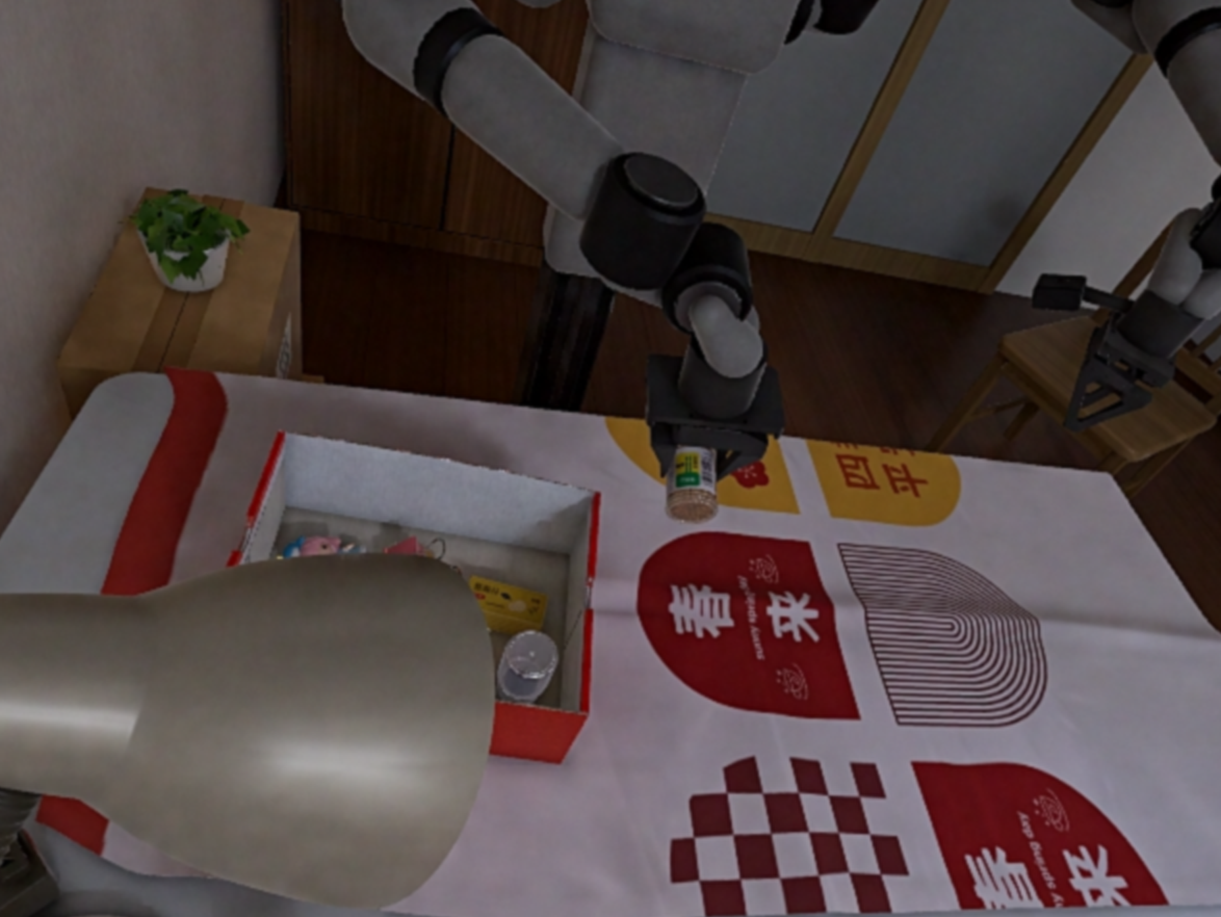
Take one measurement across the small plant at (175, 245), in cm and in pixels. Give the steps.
Real size ≈ 9.6 cm
Edge pixels: (154, 267), (213, 208)
Size in pixels = √((213 - 154)² + (267 - 208)²) = 83 px
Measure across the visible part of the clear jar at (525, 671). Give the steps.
Real size ≈ 5.7 cm
Edge pixels: (516, 699), (538, 632)
Size in pixels = √((538 - 516)² + (699 - 632)²) = 71 px
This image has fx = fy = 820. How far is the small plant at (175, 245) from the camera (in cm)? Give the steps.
Distance = focal length × real size / size in pixels = 820 × 9.6 / 83 = 94.8 cm
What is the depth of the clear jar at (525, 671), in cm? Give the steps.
Distance = focal length × real size / size in pixels = 820 × 5.7 / 71 = 65.8 cm
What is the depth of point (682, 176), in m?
0.488
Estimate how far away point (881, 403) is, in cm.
247.6
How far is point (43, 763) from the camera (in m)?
0.229
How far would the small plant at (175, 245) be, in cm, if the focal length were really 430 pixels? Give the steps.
Distance = focal length × real size / size in pixels = 430 × 9.6 / 83 = 49.7 cm
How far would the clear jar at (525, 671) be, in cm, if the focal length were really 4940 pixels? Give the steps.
Distance = focal length × real size / size in pixels = 4940 × 5.7 / 71 = 396.6 cm
